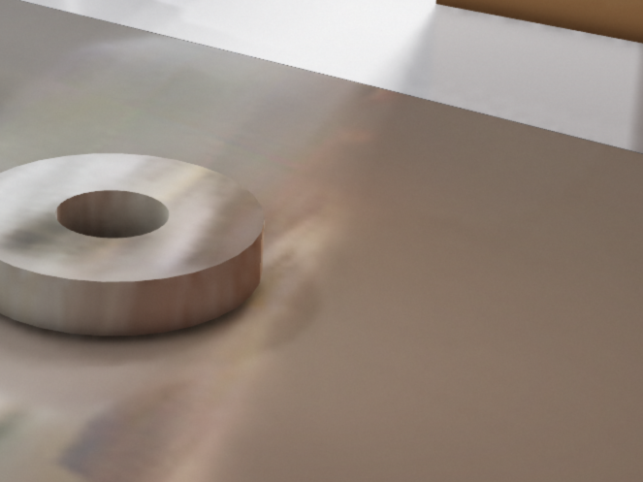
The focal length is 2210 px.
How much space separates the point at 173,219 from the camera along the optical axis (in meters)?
0.346

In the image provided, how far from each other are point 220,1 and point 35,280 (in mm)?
154

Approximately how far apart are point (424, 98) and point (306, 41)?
37 millimetres

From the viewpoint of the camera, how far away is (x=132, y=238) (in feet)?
1.114

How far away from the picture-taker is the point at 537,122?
41.6cm

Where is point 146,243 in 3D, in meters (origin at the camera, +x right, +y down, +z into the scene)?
(-0.027, 0.000, 0.338)

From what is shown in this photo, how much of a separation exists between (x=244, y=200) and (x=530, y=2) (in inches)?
5.16

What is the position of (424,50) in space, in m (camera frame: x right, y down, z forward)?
(0.021, -0.038, 0.448)

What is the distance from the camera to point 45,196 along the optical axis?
0.352 meters

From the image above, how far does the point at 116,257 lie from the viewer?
0.333 m

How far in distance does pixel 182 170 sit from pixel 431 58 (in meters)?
0.095

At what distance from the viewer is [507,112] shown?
420 mm

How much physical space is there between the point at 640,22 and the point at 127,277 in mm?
167

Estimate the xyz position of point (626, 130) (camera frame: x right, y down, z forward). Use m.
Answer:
(0.057, -0.021, 0.414)

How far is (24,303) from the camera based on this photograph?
330 millimetres

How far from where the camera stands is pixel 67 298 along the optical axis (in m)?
0.327

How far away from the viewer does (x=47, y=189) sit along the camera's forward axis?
354 millimetres

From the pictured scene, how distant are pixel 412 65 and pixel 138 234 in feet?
0.330
